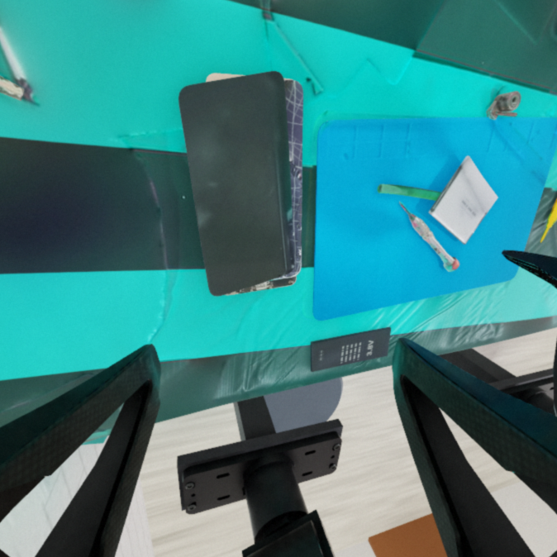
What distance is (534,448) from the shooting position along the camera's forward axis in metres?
0.05

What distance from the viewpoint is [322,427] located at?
1.205ft

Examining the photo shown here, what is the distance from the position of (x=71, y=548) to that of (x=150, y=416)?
0.03 meters

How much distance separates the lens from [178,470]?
0.31m

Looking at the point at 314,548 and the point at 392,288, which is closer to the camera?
the point at 314,548

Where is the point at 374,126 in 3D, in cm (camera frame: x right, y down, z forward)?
(8.3, -13.4, 23.4)

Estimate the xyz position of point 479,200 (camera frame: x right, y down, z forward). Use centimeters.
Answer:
(21.0, -8.4, 29.2)

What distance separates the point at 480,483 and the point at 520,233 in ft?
1.24

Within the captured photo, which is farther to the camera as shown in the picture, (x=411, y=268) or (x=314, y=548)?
(x=411, y=268)

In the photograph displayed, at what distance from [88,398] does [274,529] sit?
0.31 meters

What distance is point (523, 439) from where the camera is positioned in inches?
2.00

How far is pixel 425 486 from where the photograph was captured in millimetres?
82

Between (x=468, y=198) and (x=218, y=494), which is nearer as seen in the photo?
(x=468, y=198)

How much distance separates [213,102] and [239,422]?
40.8cm

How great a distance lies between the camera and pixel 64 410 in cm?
6.0

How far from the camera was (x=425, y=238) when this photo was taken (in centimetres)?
29.4

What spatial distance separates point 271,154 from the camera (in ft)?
0.65
